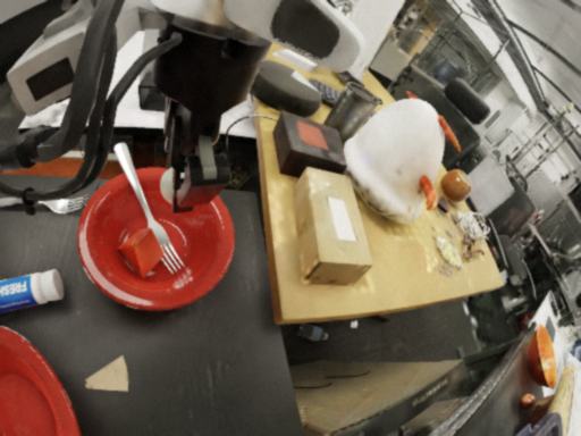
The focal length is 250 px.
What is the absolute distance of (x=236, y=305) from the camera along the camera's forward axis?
28.7 cm

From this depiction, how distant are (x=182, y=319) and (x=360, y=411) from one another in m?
0.352

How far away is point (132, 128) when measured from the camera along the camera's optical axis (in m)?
0.491

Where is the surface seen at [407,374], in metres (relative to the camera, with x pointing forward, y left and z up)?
(0.507, -0.293, -0.389)

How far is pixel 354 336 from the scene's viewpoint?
3.732 ft

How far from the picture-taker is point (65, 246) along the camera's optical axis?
223 mm

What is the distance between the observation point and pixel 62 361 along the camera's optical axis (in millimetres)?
157

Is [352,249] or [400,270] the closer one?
[352,249]

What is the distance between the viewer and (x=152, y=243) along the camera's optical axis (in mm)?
250

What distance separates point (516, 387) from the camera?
28.9 cm

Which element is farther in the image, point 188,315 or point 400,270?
point 400,270

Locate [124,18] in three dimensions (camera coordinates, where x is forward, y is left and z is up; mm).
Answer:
(69, 72, 86)

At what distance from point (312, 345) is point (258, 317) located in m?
0.873

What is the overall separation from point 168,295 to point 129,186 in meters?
0.146

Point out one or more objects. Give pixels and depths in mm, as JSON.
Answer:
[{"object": "cardboard box", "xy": [337, 211], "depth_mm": 352}, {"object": "dark box", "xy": [291, 141], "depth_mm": 390}, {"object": "utensil", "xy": [128, 172], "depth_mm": 262}]

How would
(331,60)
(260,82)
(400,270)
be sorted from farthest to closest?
(260,82) > (400,270) > (331,60)

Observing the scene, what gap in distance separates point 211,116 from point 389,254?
14.61 inches

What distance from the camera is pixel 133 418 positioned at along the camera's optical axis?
0.162m
